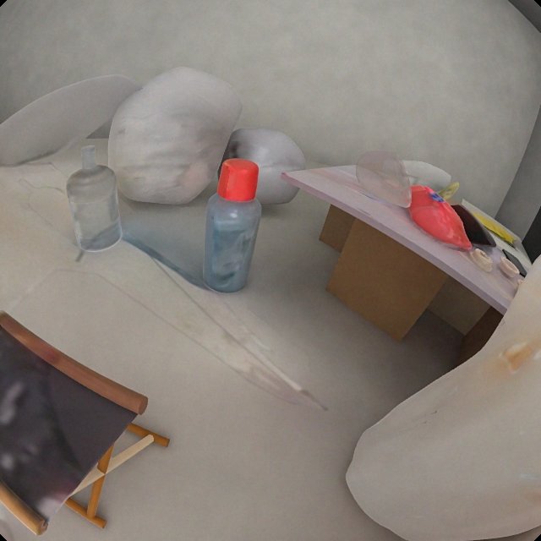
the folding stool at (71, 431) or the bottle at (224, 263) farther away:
the bottle
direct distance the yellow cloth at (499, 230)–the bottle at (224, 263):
114.0cm
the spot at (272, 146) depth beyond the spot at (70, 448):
87.9cm
